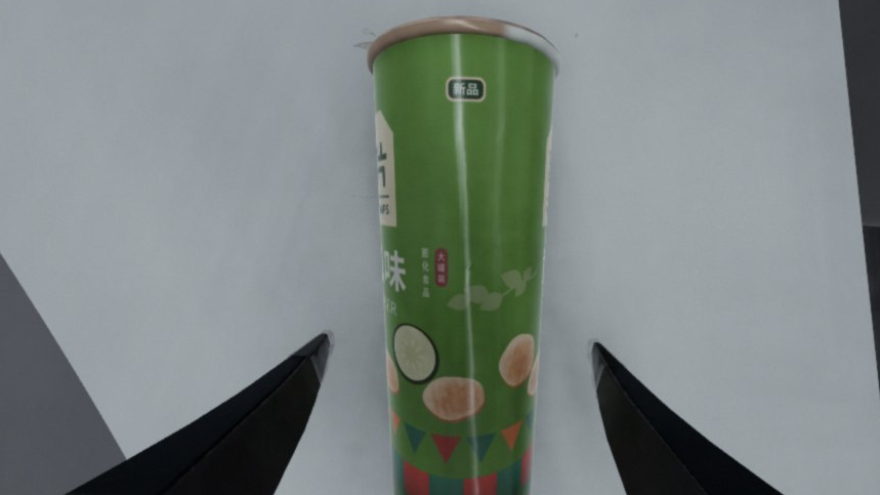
| the spot at x=344, y=367 from fingertips, gripper axes | left: 0.070 m, down: 0.059 m, forward: 0.041 m |
| the spot at x=508, y=48 from fingertips, gripper axes | right: 0.014 m, up: 0.088 m, forward: 0.028 m |
